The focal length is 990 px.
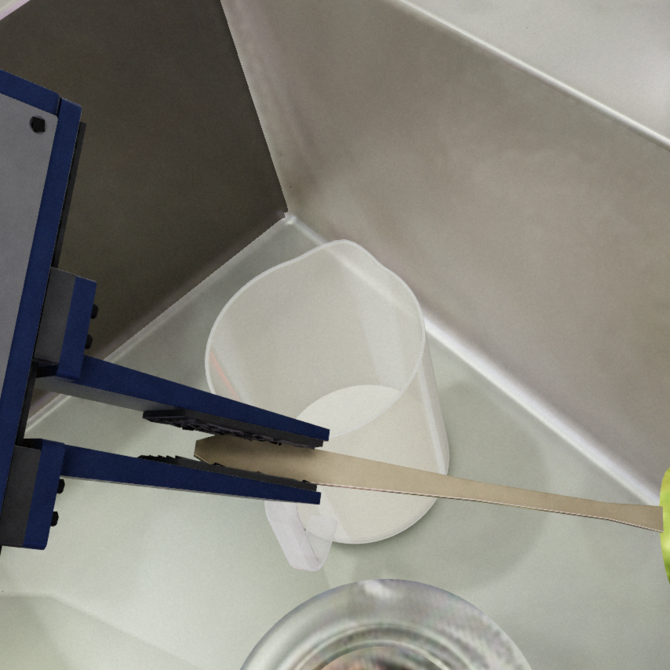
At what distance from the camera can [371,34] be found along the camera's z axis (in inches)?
15.69

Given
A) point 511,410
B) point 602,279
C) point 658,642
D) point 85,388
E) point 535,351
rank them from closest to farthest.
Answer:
point 85,388 < point 602,279 < point 658,642 < point 535,351 < point 511,410

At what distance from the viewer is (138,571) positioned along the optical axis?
0.496 metres

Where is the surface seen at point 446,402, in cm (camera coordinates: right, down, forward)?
(5.7, 3.5, 50.6)

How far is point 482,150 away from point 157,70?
7.27 inches

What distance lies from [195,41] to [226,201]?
0.101 meters

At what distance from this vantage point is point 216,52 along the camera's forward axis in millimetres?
503

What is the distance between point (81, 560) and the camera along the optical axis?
1.658 feet

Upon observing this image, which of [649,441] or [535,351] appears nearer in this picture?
[649,441]

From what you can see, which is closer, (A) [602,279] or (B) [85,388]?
(B) [85,388]

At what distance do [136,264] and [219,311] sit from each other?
0.056 meters

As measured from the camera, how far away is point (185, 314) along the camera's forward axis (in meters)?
0.573

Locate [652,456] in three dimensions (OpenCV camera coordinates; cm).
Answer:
(13.9, 5.4, 43.7)

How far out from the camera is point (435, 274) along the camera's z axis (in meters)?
0.495

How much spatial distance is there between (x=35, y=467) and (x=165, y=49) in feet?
0.981

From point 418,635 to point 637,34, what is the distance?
0.271 meters

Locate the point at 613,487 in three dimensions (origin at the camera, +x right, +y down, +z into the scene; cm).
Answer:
(12.9, 7.1, 46.1)

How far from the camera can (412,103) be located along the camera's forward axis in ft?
1.338

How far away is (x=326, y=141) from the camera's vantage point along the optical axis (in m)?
0.498

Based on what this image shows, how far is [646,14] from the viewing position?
0.336 metres

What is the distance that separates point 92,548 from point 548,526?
0.752 ft

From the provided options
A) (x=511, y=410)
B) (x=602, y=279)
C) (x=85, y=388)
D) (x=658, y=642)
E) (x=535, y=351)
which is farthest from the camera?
(x=511, y=410)

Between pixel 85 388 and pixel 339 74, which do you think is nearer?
pixel 85 388
